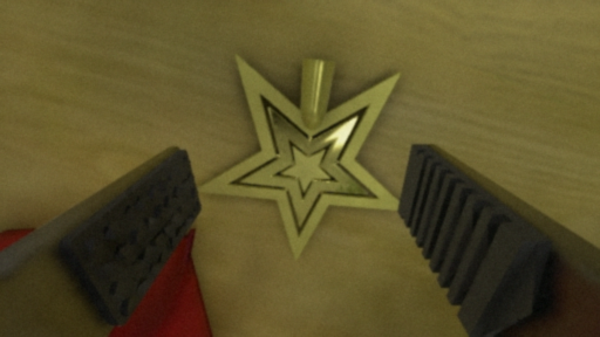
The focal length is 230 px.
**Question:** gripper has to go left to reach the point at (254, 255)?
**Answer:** yes

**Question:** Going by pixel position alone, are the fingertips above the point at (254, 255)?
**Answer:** yes

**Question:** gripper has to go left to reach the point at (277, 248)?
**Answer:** yes

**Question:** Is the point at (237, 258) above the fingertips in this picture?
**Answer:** no

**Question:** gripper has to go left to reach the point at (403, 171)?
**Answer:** no

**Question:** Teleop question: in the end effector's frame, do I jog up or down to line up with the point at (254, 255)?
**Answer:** down

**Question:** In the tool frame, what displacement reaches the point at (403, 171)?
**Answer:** 2.8 inches right, 1.5 inches down and 3.2 inches forward

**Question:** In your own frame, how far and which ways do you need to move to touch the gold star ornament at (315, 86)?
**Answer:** 0.3 inches right, 0.8 inches up and 2.8 inches forward

